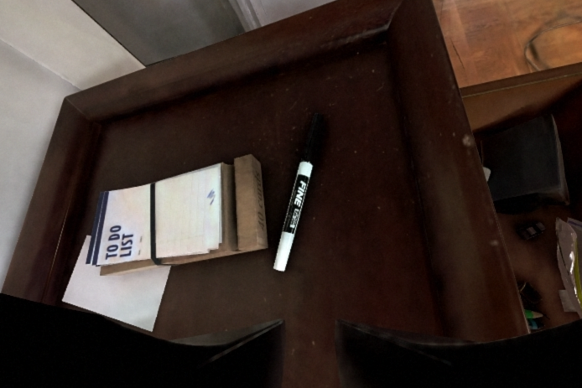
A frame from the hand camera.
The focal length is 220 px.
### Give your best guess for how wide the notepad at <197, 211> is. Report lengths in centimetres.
Roughly 8.0cm.

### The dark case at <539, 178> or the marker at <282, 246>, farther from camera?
The dark case.

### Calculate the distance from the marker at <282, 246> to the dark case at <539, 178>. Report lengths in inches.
Roughly 9.7in.

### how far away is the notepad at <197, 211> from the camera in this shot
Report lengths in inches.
Roughly 7.2in.

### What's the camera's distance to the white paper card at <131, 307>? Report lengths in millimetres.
Roughly 203mm.

